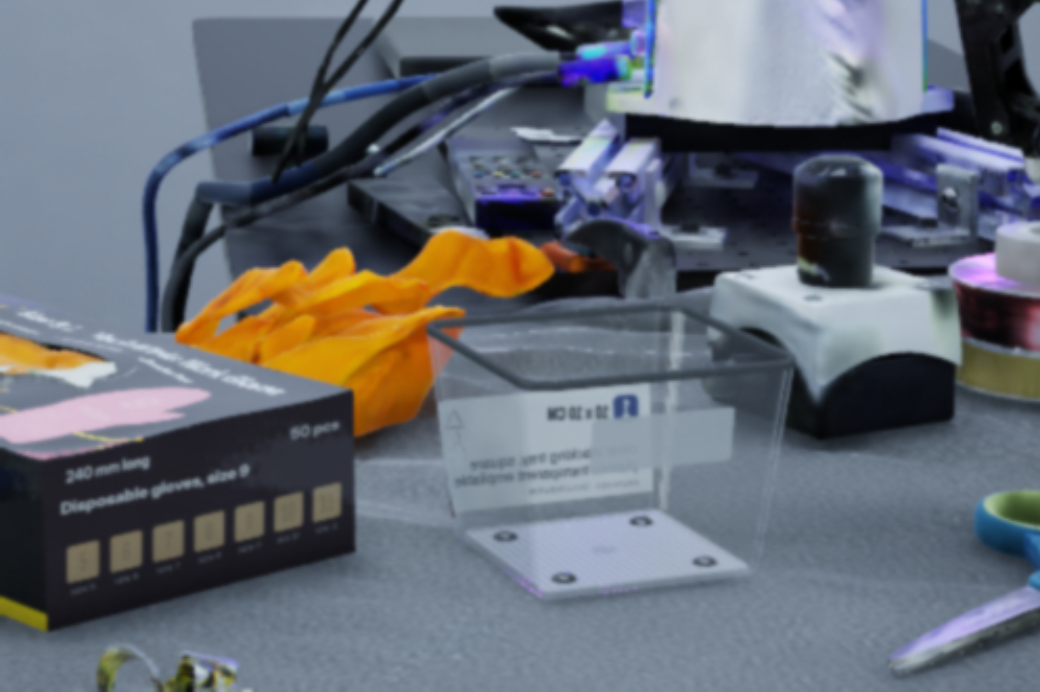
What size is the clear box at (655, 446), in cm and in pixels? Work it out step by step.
Actual span: about 12.1 cm
Edge pixels: (443, 463), (782, 436)
Apparent span = sqrt((782 - 443)^2 + (463 - 436)^2) = 340 px
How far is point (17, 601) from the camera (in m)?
0.961
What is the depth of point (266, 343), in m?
1.208
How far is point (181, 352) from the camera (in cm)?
108.1
